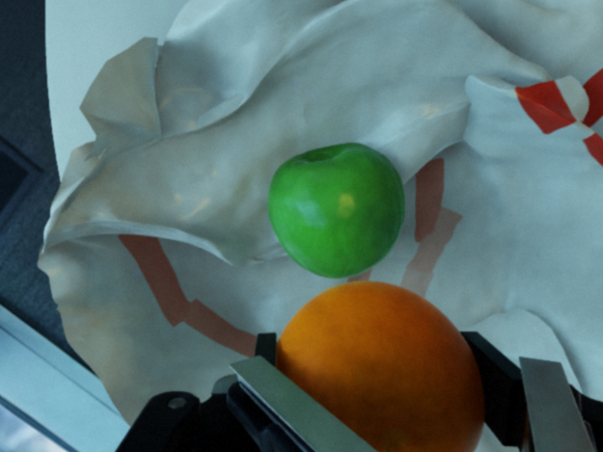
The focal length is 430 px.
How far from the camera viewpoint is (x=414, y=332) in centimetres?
13.4

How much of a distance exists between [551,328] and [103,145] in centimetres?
28.3

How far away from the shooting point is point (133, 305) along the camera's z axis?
253 mm

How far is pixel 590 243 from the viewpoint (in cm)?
25.4

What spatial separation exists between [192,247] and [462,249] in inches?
7.25

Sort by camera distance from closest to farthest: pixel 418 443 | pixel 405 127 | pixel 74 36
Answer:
pixel 418 443 < pixel 405 127 < pixel 74 36

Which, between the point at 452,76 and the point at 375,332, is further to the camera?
the point at 452,76

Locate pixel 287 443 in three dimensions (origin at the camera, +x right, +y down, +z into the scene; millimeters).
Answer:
(-3, 45, 86)

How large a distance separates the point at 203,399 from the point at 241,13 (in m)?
0.207

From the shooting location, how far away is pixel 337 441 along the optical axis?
0.267 feet

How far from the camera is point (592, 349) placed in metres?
0.264

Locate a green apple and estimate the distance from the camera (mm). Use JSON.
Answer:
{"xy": [342, 191], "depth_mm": 215}

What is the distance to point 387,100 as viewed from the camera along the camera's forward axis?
9.29 inches

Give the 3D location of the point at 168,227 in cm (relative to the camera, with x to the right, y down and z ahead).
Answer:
(-7.4, 0.1, 23.2)

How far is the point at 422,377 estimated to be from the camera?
0.127 metres

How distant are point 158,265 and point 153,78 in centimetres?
12.3

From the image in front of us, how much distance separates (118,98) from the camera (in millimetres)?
185

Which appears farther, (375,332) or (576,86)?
(576,86)
